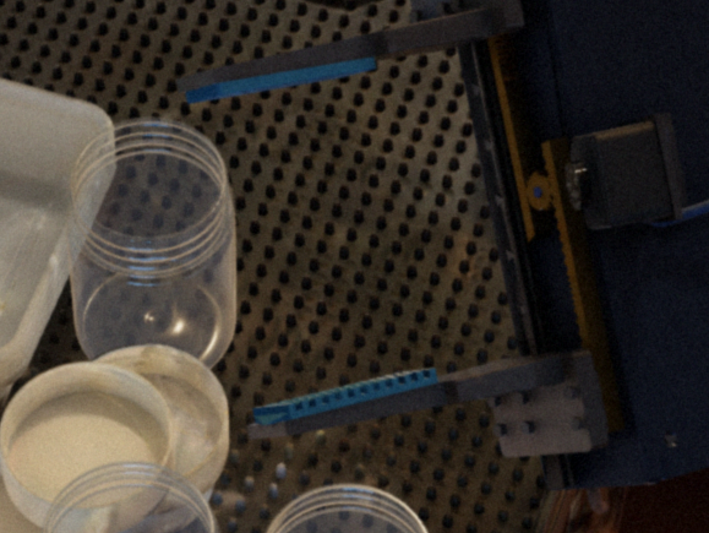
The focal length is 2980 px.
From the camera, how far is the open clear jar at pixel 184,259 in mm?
1064
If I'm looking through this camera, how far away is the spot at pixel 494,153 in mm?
793
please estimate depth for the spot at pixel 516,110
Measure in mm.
783
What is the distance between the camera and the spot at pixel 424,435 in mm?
1124
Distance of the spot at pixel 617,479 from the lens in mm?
784
